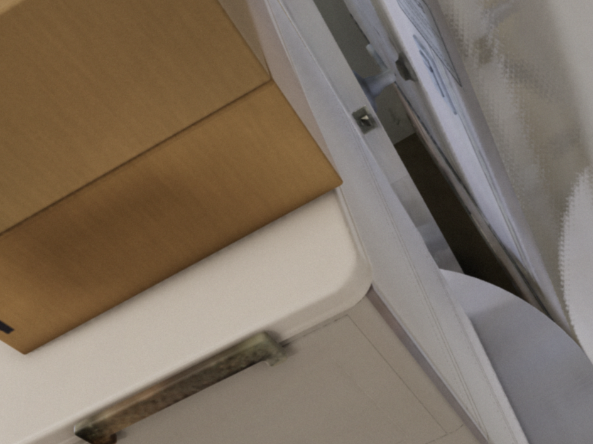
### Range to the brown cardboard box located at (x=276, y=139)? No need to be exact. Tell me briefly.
Roughly 17 inches from the viewpoint.

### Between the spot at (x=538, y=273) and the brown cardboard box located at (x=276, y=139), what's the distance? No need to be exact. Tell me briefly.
Roughly 35 inches in a straight line.

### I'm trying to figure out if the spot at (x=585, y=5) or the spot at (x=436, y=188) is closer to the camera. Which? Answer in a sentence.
The spot at (x=585, y=5) is nearer.

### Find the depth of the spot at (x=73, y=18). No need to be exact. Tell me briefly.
Approximately 14 inches.

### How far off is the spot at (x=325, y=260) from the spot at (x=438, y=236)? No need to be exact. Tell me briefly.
Best guess: 48 inches.

